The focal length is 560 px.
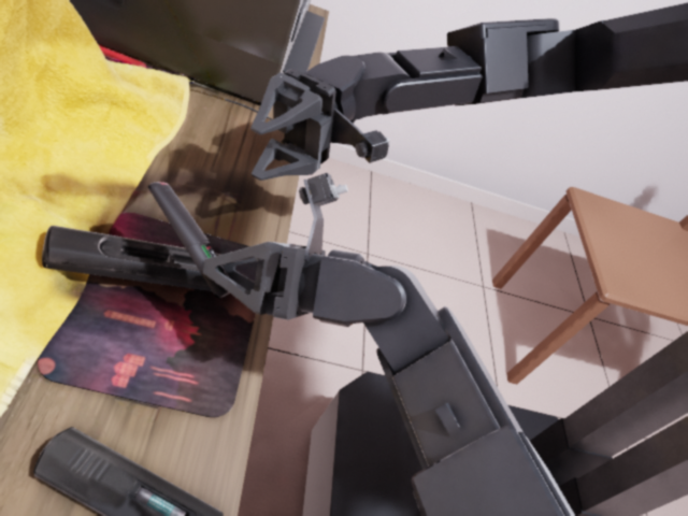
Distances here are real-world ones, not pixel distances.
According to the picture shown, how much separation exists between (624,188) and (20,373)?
2155mm

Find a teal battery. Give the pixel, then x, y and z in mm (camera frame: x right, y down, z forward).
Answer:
(160, 506), at (-152, 207, 466)

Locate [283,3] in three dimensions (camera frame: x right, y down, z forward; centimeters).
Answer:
(-8.4, -35.3, 77.8)

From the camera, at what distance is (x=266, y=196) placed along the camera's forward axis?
30.67 inches

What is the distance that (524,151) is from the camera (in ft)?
6.701

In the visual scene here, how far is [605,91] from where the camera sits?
185.2 cm

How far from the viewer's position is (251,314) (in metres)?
0.642

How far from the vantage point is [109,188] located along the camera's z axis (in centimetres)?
68.1

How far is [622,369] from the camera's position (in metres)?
1.898

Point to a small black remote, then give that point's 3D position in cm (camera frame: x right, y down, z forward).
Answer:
[173, 209], at (-16.8, -4.8, 55.3)

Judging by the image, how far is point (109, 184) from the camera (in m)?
0.684

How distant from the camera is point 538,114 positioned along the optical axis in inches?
75.94

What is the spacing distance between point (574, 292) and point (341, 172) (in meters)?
0.972

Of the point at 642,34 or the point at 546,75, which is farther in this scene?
the point at 546,75

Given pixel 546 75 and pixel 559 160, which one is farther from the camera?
pixel 559 160

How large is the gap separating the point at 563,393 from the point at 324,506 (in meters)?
0.984

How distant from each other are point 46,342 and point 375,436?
75.8 cm

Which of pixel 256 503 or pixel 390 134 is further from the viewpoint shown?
pixel 390 134

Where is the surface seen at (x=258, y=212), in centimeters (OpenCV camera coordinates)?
(-11.5, -6.1, 75.4)
